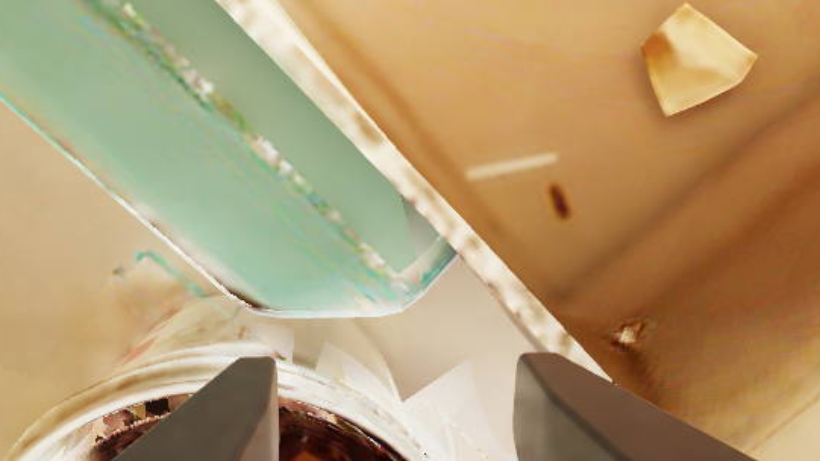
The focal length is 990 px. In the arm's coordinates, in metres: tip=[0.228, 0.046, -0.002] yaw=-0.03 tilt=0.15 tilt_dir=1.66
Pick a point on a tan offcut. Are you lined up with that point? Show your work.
Tan offcut: pixel (681, 76)
Going straight down, the gripper lands at: (367, 229)
Error right in the image ≈ 0.060 m
Error up in the image ≈ 0.031 m
Image right, in the arm's axes = (cos(yaw), sin(yaw)) = (cos(-0.03), sin(-0.03)) = (1.000, -0.030)
Image up, in the arm's axes = (-sin(yaw), cos(yaw)) = (0.030, 1.000)
Move = error right × image right + error up × image up = 0.060 × (1.000, -0.030) + 0.031 × (0.030, 1.000) = (0.061, 0.029) m
Goal = tip + move = (0.228, 0.046) + (0.061, 0.029) = (0.289, 0.075) m
Length of the move = √(0.061² + 0.029²) = 0.068 m
Lined up (within 0.02 m)? 0.068 ≥ 0.02, so no
